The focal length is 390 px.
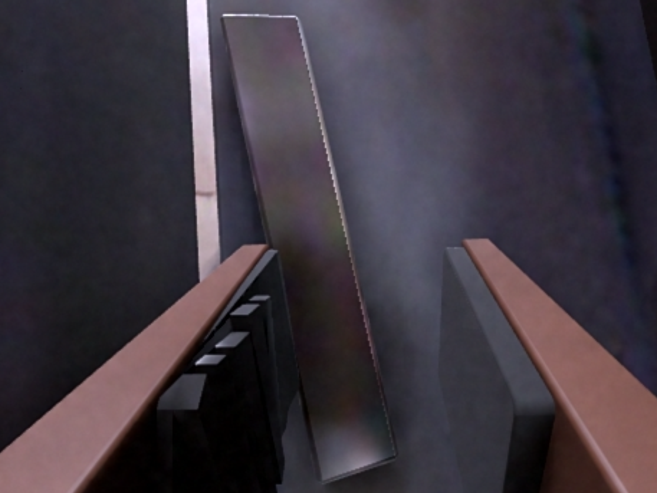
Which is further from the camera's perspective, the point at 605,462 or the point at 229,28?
the point at 229,28

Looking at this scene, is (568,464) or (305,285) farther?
(305,285)

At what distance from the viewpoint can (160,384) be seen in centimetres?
3.3

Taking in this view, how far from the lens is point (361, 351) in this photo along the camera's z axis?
0.248ft

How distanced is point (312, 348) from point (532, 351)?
0.162 feet

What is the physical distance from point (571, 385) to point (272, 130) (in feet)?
0.24

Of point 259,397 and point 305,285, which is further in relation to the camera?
point 305,285

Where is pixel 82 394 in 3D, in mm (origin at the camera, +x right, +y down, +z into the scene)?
(-19, 12, 32)

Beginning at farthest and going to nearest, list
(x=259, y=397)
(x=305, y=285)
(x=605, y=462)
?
(x=305, y=285)
(x=259, y=397)
(x=605, y=462)

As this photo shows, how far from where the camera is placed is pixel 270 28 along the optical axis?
0.294 feet

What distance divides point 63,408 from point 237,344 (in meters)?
0.01

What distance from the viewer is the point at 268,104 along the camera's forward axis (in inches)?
3.38

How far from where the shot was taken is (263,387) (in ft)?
0.15

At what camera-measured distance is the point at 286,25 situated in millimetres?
90

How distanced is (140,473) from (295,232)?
5.5 cm

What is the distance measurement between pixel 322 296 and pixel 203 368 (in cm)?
4.4

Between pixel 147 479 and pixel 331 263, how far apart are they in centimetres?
5.3

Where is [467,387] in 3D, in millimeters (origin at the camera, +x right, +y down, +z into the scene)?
(17, 17, 43)

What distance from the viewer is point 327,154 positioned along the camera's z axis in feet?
0.28

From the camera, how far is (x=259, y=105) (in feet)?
0.28

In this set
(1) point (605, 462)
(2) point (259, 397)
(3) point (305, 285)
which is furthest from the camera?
(3) point (305, 285)

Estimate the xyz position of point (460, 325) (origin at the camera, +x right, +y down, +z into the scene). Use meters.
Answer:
(0.017, 0.010, 0.047)

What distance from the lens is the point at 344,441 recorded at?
0.235ft
